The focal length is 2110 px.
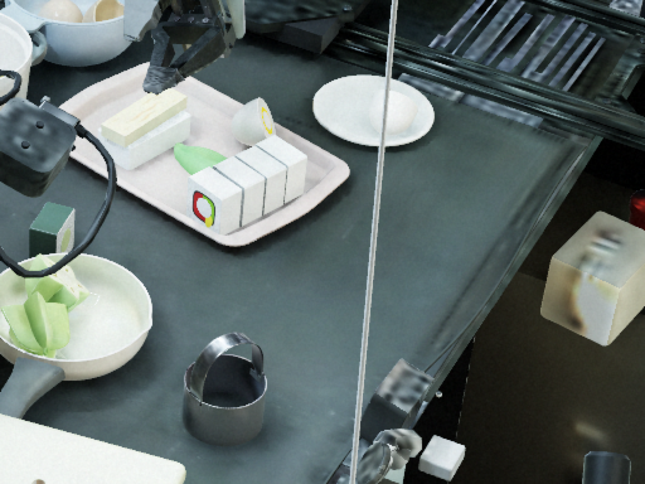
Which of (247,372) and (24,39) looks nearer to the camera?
(247,372)

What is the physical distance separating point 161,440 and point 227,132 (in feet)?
1.181

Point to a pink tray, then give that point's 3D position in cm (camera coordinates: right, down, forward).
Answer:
(329, 172), at (0.5, -5.5, 164.7)

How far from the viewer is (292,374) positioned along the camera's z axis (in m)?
1.470

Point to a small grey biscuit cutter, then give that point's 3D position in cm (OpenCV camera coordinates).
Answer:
[246, 374], at (-5.2, 9.0, 143.3)

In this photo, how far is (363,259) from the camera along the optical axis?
1581 millimetres

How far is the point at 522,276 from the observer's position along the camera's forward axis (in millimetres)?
1916

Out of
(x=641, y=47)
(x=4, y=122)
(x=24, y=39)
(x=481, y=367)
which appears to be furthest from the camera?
(x=481, y=367)

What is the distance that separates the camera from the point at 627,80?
1.817m

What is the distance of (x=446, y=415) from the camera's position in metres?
2.146

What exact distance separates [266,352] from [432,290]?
0.484 feet

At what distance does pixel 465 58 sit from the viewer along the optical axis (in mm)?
1781

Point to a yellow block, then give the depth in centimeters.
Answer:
(160, 111), 164.3 centimeters

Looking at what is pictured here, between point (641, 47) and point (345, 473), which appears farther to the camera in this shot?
point (641, 47)

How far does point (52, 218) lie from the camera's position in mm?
1522

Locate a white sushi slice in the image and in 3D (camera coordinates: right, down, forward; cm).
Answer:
[239,178], at (-6.2, -4.8, 157.8)

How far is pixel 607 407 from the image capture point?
195.8 centimetres

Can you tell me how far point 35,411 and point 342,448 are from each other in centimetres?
20.7

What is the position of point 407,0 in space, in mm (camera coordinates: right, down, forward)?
(76, -216, 1885)

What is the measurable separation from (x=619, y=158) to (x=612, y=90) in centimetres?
23.2

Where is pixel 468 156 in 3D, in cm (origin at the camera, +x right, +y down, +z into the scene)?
(11.7, -6.9, 170.0)
